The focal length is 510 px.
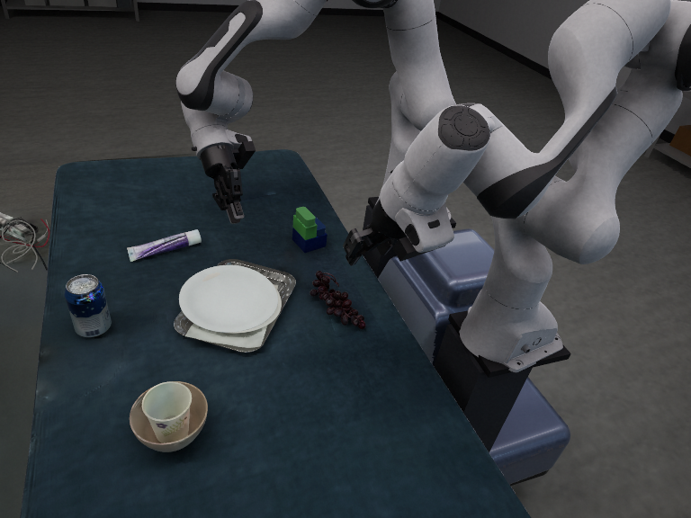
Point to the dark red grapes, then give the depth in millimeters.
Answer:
(336,298), 1100 millimeters

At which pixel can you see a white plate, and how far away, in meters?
(228, 298), 1.104 meters

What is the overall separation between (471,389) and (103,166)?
3.930 ft

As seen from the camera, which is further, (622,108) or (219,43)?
(219,43)

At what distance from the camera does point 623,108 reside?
84.8 cm

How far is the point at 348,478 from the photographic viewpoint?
82.5 centimetres

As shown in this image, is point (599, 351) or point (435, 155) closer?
point (435, 155)

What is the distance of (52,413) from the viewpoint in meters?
0.859

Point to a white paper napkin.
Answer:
(202, 334)

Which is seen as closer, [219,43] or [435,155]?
[435,155]

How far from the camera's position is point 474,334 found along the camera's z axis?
3.456 ft

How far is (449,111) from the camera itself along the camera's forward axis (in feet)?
2.123

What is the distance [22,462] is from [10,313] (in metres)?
0.717

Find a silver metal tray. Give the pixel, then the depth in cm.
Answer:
(288, 281), 117.7 cm

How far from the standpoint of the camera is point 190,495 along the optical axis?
0.777m

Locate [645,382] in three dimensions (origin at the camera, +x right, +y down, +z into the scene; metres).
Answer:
(1.262, 0.520, 2.148)

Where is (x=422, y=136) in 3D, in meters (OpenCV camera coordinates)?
(0.100, -0.159, 0.662)

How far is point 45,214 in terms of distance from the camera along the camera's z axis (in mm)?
2601

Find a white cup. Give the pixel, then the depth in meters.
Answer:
(174, 397), 0.847 meters

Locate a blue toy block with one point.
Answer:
(300, 241)

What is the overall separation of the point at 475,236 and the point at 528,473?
0.740m

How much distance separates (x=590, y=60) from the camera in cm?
72.1

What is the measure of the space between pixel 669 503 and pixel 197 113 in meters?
1.925
